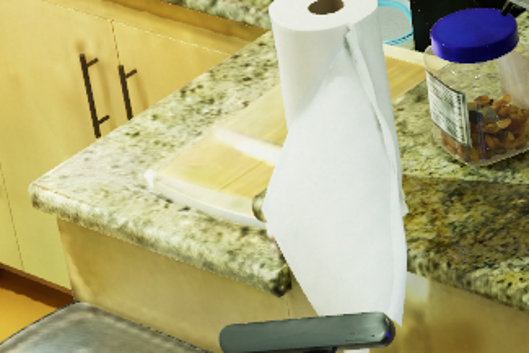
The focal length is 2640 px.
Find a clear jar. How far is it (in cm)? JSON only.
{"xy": [472, 101], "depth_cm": 342.4}
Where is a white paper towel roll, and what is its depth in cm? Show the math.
Location: (345, 230)
Edge pixels: (279, 153), (400, 155)
Size in the image = √((400 - 279)² + (155 - 153)²) = 121 px
Actual size ≈ 15.4 cm
Distance = focal length · actual size / size in the image = 2640 · 15.4 / 121 = 336.0 cm
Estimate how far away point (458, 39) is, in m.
3.42
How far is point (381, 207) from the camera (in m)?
3.26
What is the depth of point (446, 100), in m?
3.46
